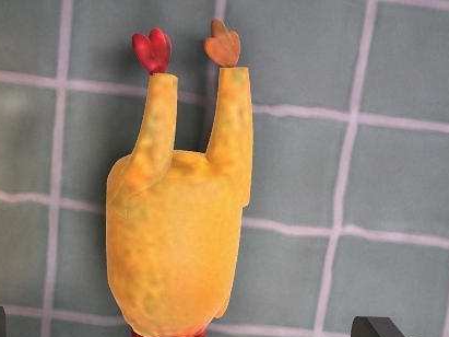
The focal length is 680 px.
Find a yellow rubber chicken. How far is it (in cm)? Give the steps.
Location: (170, 298)
Edge pixels: (106, 223), (240, 232)
Span in the image = √((240 - 106)² + (232 - 223)²) = 134 px
Real span ≈ 4.1 cm
Depth = focal length · real span / span in the image = 680 · 4.1 / 134 = 20.8 cm
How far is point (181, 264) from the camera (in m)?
0.20
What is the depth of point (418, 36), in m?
0.22
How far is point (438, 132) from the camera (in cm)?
23.0
